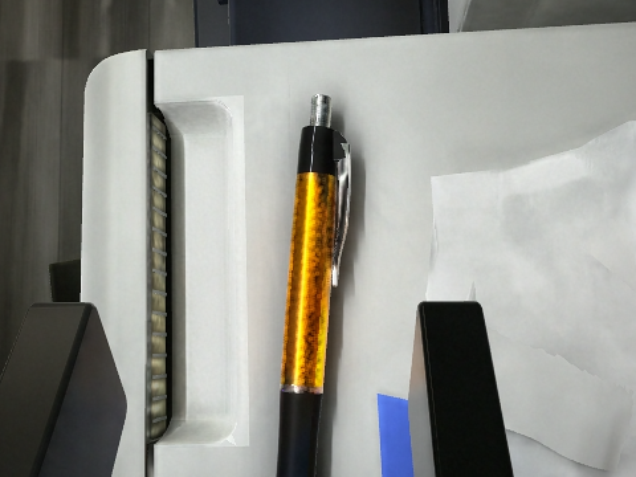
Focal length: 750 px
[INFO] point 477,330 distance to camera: 81 mm
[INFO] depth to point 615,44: 226 mm
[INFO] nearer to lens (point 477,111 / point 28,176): point 477,111
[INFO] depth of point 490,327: 211 mm
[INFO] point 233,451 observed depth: 220 mm
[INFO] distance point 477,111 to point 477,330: 157 mm
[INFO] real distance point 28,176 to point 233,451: 1182 mm
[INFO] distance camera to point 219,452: 220 mm
